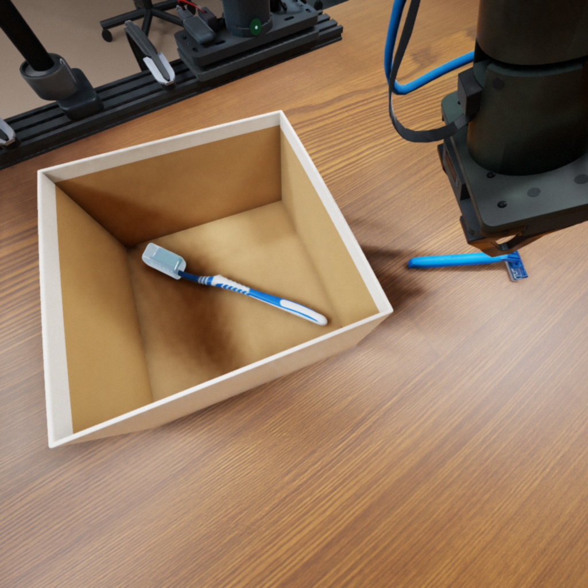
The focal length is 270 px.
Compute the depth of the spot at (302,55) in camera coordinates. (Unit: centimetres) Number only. 41
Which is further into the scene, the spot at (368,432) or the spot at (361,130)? spot at (361,130)
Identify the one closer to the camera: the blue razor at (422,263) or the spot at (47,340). spot at (47,340)
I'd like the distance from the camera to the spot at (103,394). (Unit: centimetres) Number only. 17
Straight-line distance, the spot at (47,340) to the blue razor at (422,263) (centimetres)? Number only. 29
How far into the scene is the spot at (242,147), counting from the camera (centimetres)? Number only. 23
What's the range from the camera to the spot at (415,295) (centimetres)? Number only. 26
